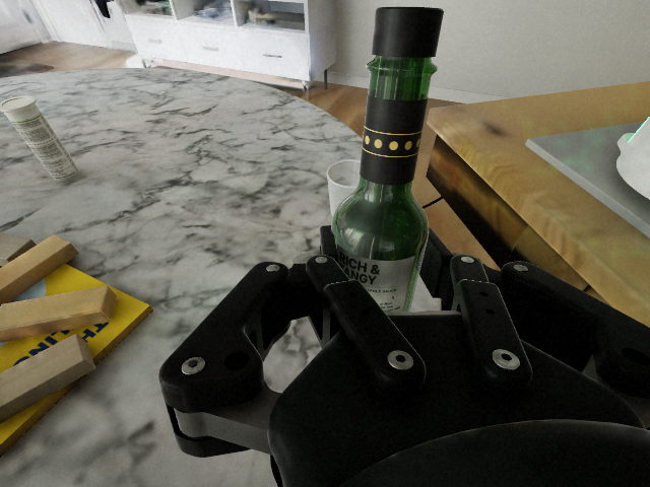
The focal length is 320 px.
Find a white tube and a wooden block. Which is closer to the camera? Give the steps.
White tube: at (39, 139), depth ≈ 35.0 cm
Wooden block: at (15, 279), depth ≈ 25.7 cm
Compare the depths: 25.7 < 35.0
Closer: wooden block
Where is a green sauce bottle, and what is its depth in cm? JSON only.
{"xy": [398, 92], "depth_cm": 11.4}
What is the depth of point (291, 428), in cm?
6.6
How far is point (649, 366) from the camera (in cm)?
8.0
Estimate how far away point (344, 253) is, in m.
0.15
